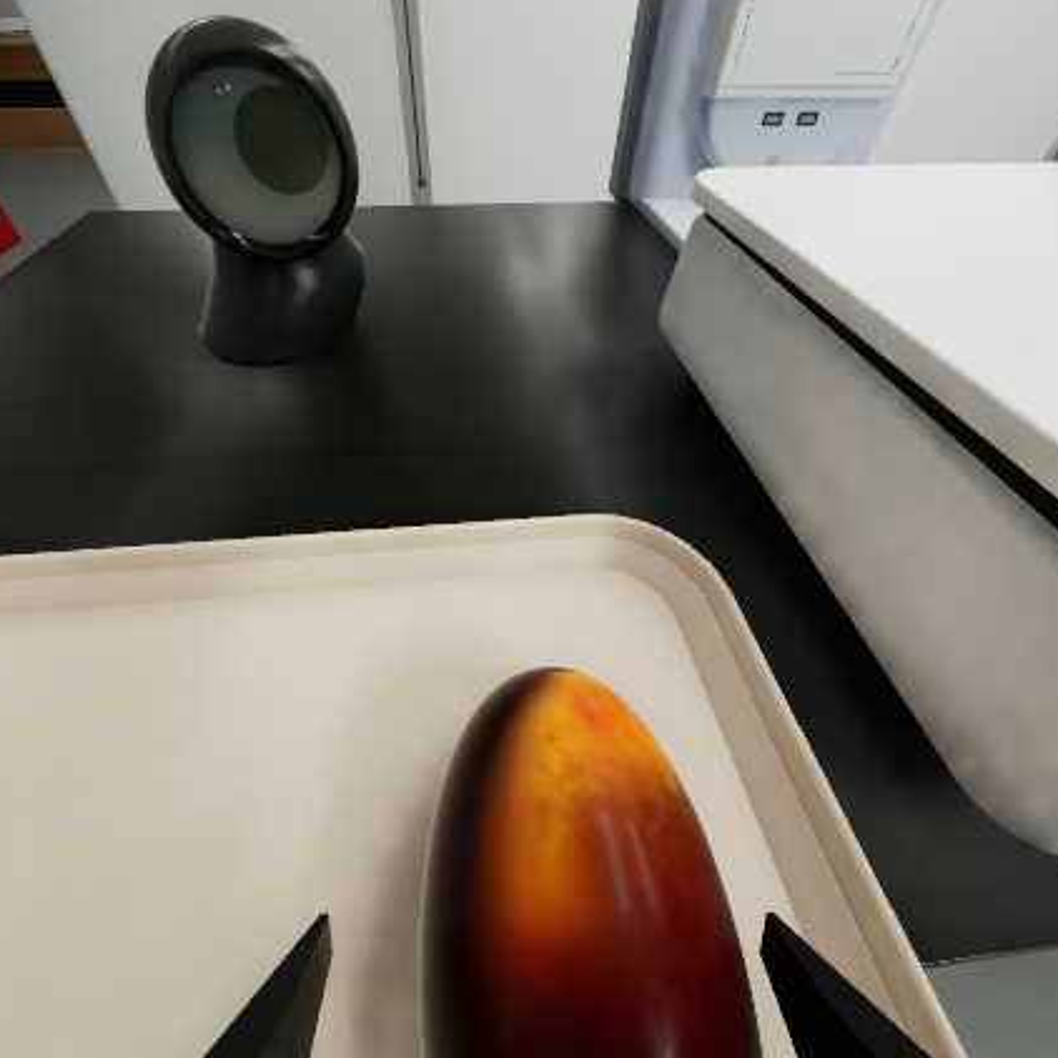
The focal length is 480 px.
Is the barcode scanner seen at (279, 241)'s width bigger than 5cm? Return JSON.
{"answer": true}
